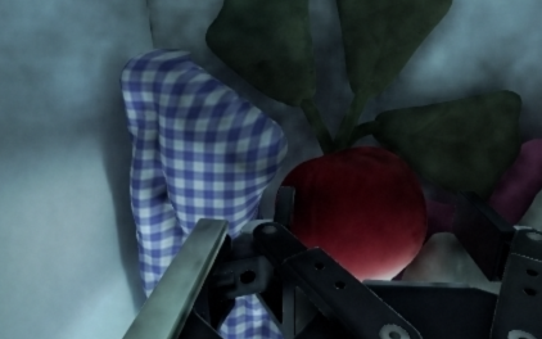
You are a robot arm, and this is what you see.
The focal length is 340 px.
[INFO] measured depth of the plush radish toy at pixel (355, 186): 146 mm
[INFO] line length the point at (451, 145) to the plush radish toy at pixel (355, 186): 74 mm
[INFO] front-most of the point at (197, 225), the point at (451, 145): the point at (197, 225)
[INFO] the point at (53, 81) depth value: 128 mm
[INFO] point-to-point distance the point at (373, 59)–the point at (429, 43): 40 mm
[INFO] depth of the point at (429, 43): 185 mm
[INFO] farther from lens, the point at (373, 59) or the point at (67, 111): the point at (373, 59)
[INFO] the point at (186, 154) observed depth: 137 mm
